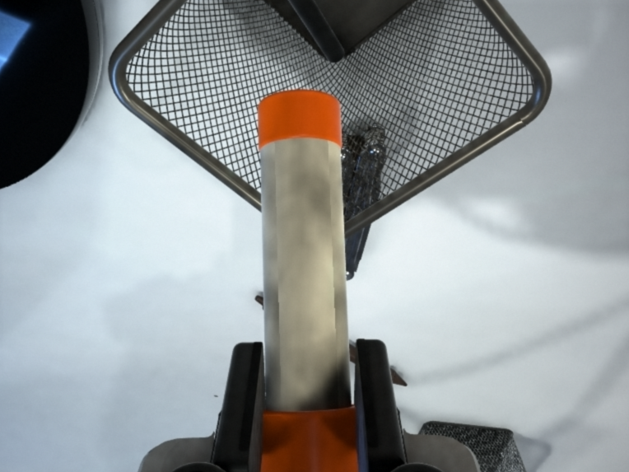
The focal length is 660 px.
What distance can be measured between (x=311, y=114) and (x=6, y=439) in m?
0.506

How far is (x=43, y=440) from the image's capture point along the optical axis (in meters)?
0.542

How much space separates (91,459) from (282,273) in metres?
0.489

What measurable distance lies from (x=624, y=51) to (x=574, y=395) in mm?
276

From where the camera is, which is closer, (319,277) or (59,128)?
(319,277)

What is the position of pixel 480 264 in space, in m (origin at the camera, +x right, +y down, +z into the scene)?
(0.098, 0.017, 0.389)

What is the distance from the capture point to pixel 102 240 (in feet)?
1.257

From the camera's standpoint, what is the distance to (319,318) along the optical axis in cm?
14.4

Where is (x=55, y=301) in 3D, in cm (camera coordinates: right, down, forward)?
(-16.7, 4.2, 42.1)

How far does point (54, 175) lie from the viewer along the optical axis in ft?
1.153

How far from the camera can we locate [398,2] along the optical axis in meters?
0.280

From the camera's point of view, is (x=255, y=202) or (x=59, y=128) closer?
(x=255, y=202)

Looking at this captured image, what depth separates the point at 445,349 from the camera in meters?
0.445

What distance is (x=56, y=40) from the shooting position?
0.280 meters

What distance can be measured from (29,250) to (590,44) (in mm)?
323

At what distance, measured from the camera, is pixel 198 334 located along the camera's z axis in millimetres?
441

